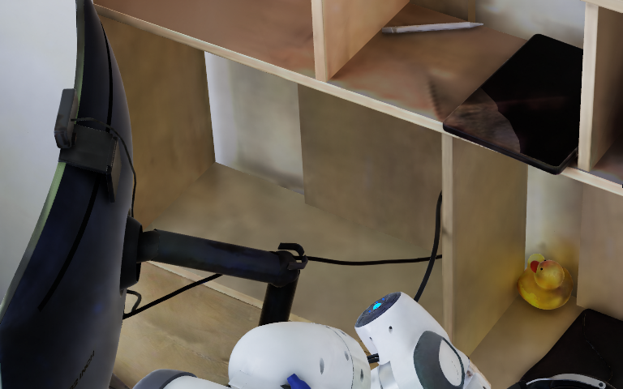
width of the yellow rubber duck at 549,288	8 cm
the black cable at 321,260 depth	274 cm
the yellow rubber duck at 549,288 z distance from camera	294 cm
